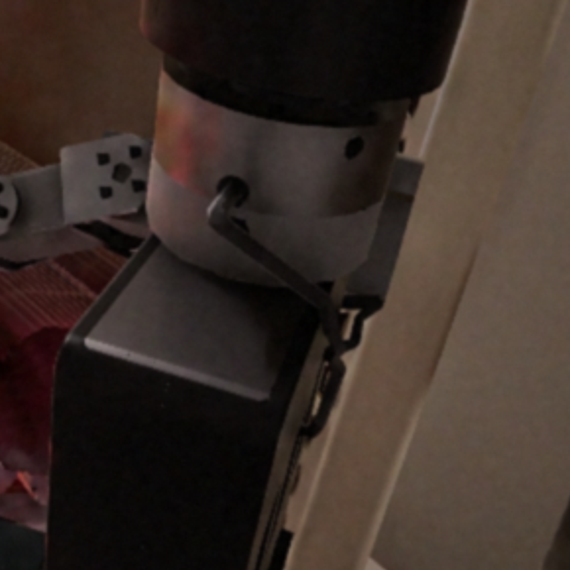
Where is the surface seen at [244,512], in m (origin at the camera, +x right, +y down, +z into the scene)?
(-0.006, 0.033, 0.122)

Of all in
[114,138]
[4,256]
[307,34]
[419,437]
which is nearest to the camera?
[307,34]

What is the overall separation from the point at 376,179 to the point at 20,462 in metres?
0.239

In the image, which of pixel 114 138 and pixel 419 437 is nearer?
pixel 114 138

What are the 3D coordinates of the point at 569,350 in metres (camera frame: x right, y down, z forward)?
(0.520, 0.121, 1.577)

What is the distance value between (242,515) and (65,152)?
5.76 inches

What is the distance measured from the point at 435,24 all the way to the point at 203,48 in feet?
0.107

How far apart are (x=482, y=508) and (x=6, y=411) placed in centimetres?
153.7

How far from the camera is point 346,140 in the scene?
127mm

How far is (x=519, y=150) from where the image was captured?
5.414 feet

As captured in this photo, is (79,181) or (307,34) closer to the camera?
(307,34)

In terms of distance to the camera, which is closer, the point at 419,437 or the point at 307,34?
the point at 307,34

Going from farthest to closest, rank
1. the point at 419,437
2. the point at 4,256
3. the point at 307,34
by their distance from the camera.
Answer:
the point at 419,437, the point at 4,256, the point at 307,34

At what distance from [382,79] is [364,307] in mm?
108

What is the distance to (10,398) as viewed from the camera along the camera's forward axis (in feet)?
1.015

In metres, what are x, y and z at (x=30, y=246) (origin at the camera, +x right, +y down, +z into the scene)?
(-0.079, -0.012, 0.255)

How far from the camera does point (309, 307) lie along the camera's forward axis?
136 mm

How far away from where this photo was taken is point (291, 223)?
133 mm

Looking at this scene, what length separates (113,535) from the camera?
5.16 inches

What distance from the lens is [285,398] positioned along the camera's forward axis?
116mm

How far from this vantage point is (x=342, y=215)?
0.136 m

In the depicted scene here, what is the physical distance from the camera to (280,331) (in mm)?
129

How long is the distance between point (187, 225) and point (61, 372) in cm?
3.4
